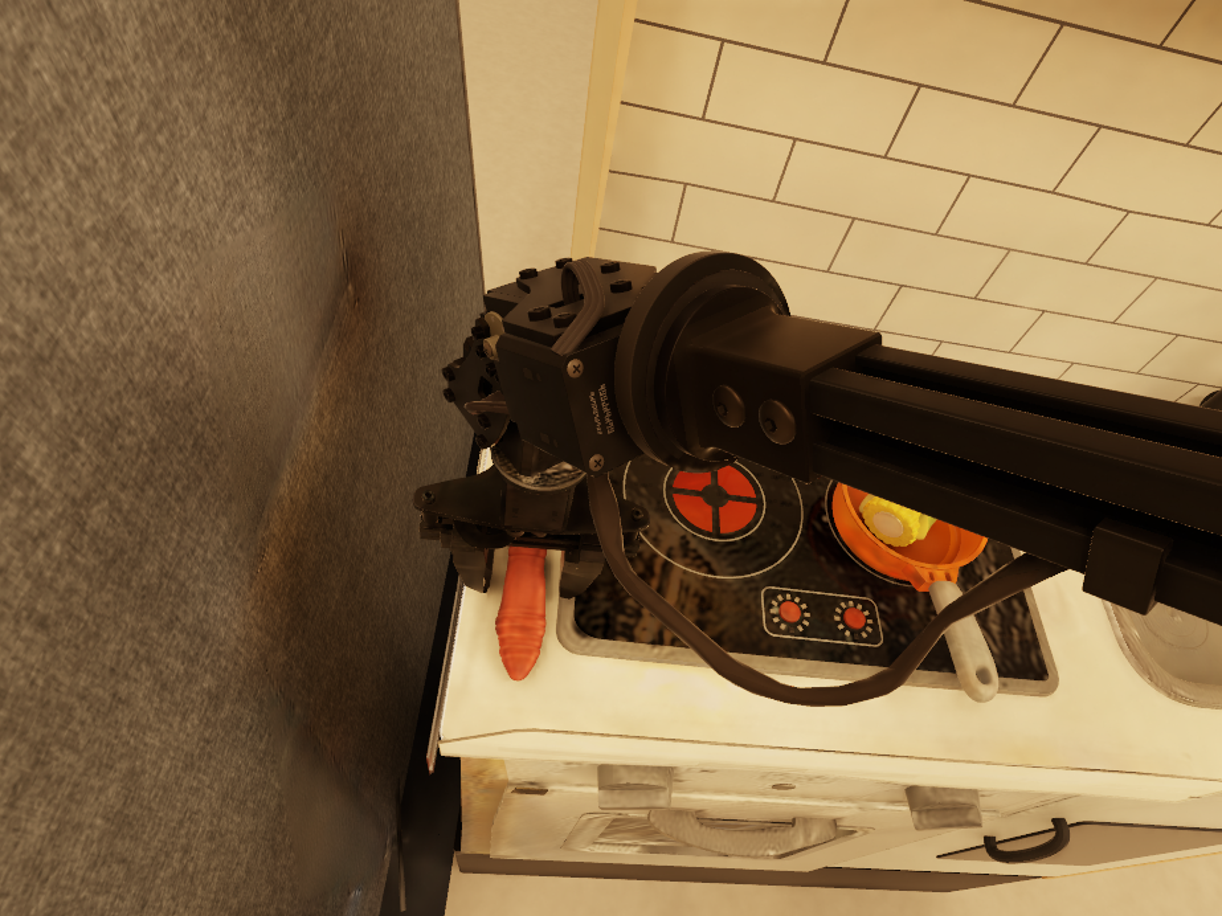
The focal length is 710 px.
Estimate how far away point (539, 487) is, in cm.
25.8
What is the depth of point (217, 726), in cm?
41.3
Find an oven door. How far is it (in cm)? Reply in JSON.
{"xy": [547, 808], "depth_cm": 46.5}
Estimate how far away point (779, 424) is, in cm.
13.3
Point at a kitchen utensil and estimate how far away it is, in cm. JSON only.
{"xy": [519, 641], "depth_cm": 33.3}
